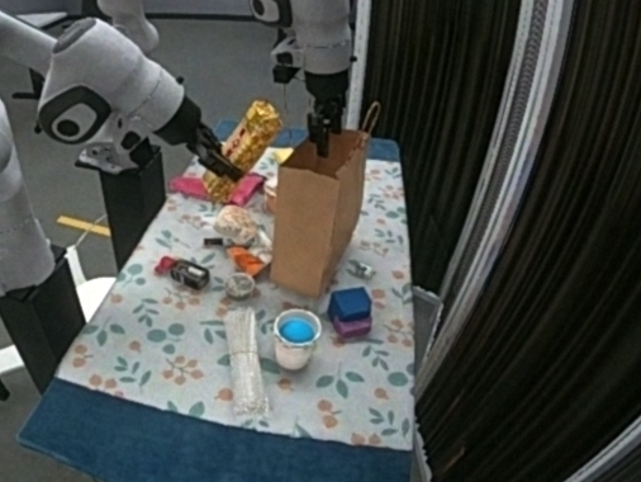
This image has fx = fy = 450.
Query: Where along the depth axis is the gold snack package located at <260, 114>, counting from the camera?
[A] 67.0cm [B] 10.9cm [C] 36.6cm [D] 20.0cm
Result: A
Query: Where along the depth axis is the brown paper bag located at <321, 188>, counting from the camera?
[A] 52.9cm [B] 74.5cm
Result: B
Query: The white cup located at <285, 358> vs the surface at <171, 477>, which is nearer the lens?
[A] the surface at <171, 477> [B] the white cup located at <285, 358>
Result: A
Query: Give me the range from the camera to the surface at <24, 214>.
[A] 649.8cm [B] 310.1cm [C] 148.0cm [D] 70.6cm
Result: D
